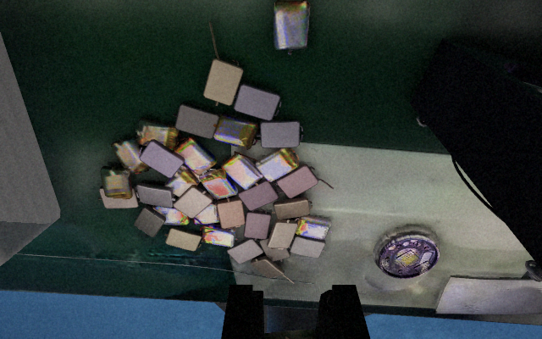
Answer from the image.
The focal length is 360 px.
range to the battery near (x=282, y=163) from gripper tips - 13 centimeters.
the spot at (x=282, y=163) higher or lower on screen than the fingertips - Higher.
